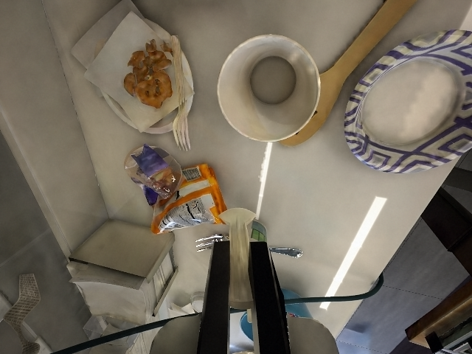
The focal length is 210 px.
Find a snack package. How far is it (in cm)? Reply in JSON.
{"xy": [149, 171], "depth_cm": 35.0}
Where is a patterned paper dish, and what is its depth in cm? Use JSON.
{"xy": [414, 82], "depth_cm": 25.2}
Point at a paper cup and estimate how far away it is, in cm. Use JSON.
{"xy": [254, 64], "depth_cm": 26.3}
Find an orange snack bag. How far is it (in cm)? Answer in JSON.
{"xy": [204, 200], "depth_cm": 34.3}
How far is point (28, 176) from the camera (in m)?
0.325
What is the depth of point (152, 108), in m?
0.328
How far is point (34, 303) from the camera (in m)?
0.318
